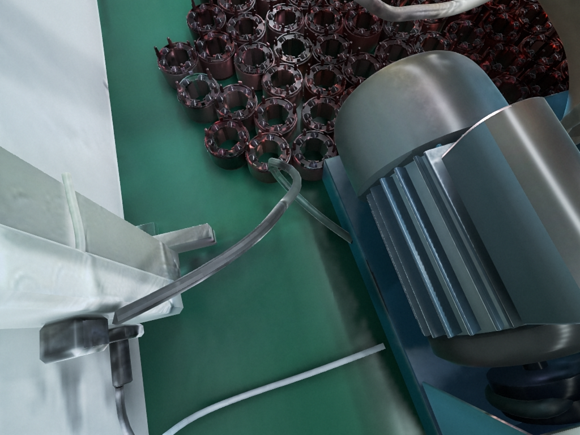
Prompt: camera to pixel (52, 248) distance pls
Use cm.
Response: Approx. 13.2 centimeters

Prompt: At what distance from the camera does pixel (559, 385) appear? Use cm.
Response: Approx. 17.2 centimeters

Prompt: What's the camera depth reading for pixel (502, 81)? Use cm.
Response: Approx. 36.4 centimeters

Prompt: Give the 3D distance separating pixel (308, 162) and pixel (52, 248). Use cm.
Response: Approx. 24.5 centimeters

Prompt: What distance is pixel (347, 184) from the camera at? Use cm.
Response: Approx. 30.1 centimeters

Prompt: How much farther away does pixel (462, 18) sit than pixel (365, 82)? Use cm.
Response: Approx. 18.5 centimeters

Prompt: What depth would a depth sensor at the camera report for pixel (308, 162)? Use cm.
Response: Approx. 33.4 centimeters

